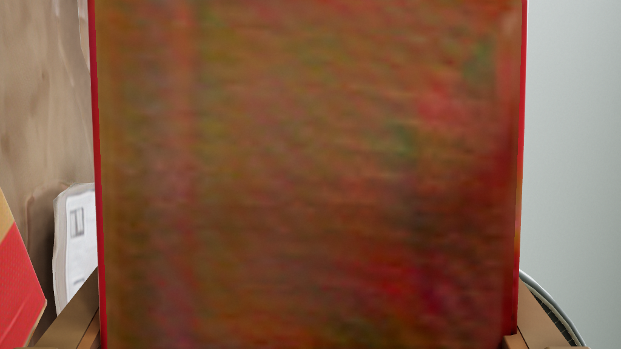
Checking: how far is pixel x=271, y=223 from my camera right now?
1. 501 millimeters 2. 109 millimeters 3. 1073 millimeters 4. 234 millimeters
2
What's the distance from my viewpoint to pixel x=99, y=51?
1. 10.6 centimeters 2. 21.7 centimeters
1
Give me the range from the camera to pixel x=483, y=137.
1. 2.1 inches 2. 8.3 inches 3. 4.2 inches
3
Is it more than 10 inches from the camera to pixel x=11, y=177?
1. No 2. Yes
2
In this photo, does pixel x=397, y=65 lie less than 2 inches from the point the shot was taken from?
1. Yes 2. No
2
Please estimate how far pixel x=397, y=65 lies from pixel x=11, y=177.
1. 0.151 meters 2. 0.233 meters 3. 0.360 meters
3
